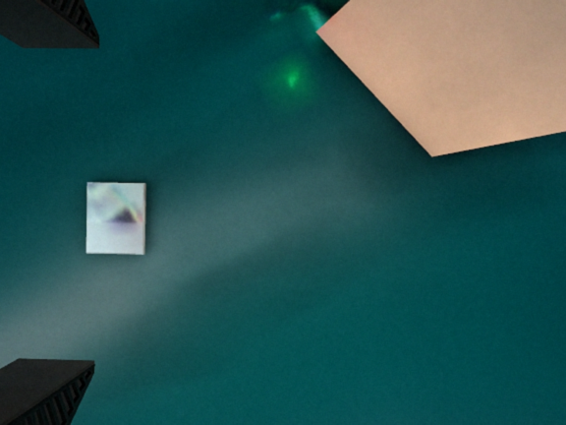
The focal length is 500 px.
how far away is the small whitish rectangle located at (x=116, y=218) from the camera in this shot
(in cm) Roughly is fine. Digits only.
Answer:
24
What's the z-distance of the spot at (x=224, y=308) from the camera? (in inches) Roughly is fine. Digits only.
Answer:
10
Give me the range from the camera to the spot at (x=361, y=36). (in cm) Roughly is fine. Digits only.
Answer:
21
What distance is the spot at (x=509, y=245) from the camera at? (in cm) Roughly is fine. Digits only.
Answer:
23
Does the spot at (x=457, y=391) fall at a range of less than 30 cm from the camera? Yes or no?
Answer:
Yes.
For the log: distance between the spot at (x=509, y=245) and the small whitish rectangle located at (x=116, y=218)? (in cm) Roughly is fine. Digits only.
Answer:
19
